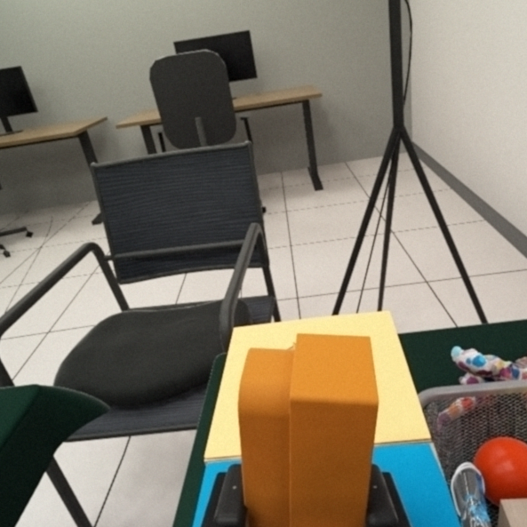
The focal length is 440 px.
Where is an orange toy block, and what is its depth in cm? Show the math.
Location: (292, 451)
Edge pixels: (239, 447), (374, 447)
Span in the image = 374 − 239 = 135 px
Real span ≈ 4.0 cm
Depth = focal length × real span / span in the image = 440 × 4.0 / 135 = 13.0 cm
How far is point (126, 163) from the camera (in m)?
1.227
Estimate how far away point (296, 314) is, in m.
1.984
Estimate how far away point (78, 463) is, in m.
1.396
